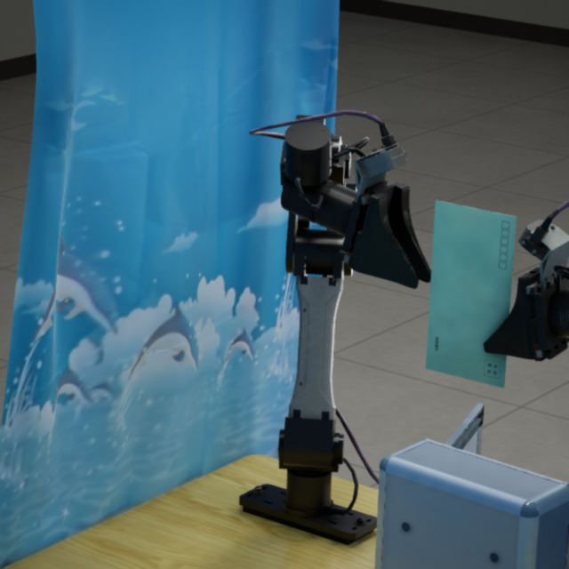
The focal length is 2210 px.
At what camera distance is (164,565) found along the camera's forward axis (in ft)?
9.647

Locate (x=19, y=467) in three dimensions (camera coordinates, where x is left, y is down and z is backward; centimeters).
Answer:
(34.6, 23.8, -288.6)

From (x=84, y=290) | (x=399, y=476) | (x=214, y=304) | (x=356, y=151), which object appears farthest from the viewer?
(x=214, y=304)

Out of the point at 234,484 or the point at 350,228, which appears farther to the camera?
the point at 234,484

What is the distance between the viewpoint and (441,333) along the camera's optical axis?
2715 millimetres

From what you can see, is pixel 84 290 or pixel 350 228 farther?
pixel 84 290

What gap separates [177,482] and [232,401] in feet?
0.501

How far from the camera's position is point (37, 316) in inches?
111.19

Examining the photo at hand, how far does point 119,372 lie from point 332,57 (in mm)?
606

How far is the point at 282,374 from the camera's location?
11.000 ft

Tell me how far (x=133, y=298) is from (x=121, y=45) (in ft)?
1.147

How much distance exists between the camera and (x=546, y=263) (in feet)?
8.487

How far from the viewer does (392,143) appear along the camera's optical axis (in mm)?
2704

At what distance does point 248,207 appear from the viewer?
318.5cm

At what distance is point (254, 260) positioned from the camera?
3228 millimetres

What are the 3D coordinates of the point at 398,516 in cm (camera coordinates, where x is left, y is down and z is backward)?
(-13.3, 26.9, -256.7)

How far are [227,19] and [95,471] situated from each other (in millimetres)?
647
